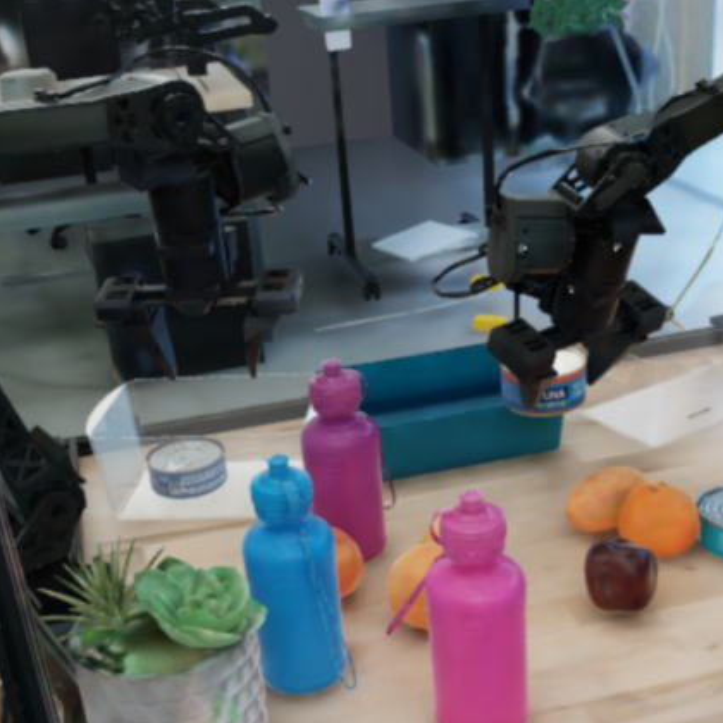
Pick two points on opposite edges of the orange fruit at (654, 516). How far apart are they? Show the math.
Physical size ≈ 7.1 cm
Endpoints: (624, 501), (696, 537)
Apparent size = √((696 − 624)² + (537 − 501)²) = 80 px
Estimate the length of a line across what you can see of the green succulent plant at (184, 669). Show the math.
Physical size ≈ 12.6 cm
Endpoints: (84, 706), (258, 643)
Apparent size = √((258 − 84)² + (706 − 643)²) = 185 px
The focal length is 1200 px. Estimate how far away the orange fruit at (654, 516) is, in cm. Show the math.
Distance = focal length × physical size ÷ apparent size = 1200 × 7.1 ÷ 80 = 106.5 cm
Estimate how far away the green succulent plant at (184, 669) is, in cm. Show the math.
Distance = focal length × physical size ÷ apparent size = 1200 × 12.6 ÷ 185 = 81.7 cm
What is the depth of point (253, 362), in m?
1.10
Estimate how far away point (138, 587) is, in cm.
82.4
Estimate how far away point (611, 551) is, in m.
1.01
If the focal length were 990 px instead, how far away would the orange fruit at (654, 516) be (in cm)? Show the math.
Distance = focal length × physical size ÷ apparent size = 990 × 7.1 ÷ 80 = 87.9 cm
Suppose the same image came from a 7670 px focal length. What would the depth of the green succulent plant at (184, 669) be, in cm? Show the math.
Distance = focal length × physical size ÷ apparent size = 7670 × 12.6 ÷ 185 = 522.4 cm
